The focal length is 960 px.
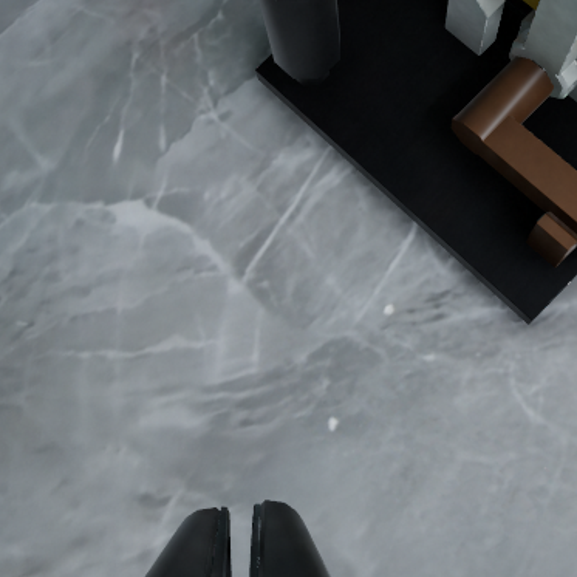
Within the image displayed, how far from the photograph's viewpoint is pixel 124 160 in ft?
1.06

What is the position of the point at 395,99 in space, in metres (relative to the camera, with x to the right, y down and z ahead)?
(0.035, -0.062, 0.311)

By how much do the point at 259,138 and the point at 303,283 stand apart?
5.3 centimetres

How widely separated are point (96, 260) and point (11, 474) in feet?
0.24

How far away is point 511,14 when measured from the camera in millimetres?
313

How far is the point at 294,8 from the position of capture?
254mm

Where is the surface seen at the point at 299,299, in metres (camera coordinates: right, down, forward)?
(0.003, 0.003, 0.309)

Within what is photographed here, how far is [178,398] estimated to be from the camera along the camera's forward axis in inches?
12.06

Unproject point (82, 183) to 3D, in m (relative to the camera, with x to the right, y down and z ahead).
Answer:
(-0.070, -0.036, 0.324)

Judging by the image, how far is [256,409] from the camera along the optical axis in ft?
0.99

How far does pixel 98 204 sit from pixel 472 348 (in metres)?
0.13

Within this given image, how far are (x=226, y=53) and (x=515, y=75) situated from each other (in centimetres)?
10.2

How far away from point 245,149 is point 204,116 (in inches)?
0.74

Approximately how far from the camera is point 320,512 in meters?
0.29

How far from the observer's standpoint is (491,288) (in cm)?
30.1

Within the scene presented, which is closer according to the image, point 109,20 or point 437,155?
point 437,155

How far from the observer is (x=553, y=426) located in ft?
0.96

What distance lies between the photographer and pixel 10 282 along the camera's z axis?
1.049 feet

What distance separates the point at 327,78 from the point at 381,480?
0.13 m
